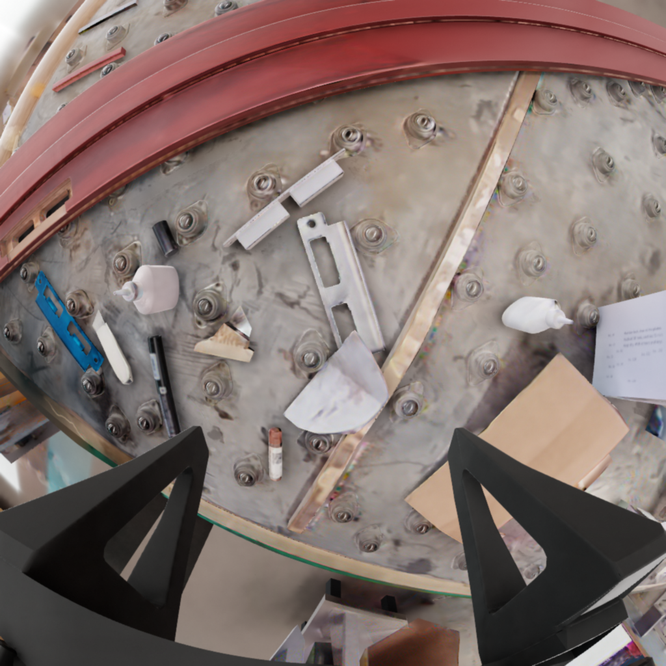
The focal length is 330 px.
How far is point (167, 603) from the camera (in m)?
0.06
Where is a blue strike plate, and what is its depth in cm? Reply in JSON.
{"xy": [71, 344], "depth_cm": 28.3}
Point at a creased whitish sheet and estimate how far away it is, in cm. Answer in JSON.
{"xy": [346, 380], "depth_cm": 27.9}
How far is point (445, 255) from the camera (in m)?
0.26
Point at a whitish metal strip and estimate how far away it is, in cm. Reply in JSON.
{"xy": [261, 220], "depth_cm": 25.1}
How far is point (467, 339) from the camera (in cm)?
28.4
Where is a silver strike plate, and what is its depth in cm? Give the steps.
Pixel: (356, 287)
Edges: (319, 291), (364, 277)
Size in pixels = sqrt((364 - 319)**2 + (291 - 277)**2) = 47 px
Actual size ~ 3.9 cm
Distance from the camera = focal length * actual size / size in pixels = 330 * 3.9 / 47 = 27.4 cm
